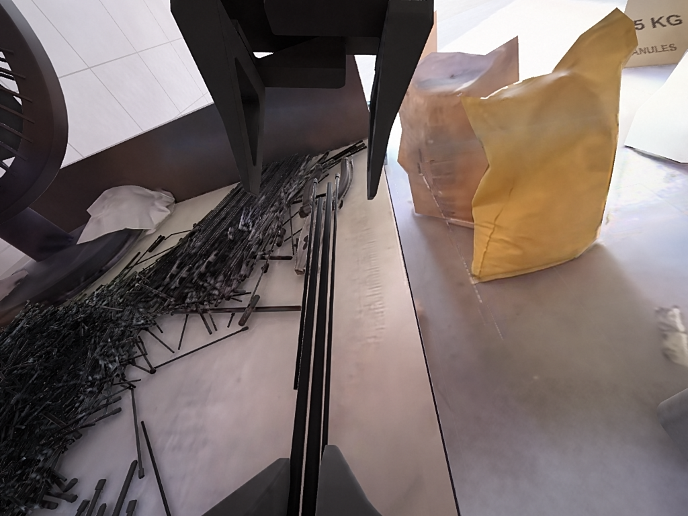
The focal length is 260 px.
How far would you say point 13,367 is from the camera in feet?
0.697

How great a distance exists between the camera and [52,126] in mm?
308

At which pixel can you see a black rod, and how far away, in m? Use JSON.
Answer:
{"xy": [312, 469], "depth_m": 0.068}

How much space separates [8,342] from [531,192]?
105.0cm

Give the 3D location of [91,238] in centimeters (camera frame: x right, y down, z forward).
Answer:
(-36.7, -2.9, 38.0)

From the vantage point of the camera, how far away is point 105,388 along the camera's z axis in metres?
0.214

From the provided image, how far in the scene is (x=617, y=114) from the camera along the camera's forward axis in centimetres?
59.6

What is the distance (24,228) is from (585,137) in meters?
1.090

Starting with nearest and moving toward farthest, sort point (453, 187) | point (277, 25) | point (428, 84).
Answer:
point (277, 25) < point (428, 84) < point (453, 187)

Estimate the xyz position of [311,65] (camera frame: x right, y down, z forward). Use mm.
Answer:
(-19, -110, 150)

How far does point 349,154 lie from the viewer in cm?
36.6

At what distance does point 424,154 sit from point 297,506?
1.126 meters

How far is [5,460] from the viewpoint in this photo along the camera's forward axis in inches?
7.36

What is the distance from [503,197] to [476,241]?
177 millimetres

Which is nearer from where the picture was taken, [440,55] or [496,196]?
[496,196]

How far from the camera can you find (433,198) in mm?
1162

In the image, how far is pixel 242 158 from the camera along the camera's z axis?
12.7cm

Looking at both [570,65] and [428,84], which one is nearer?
[570,65]
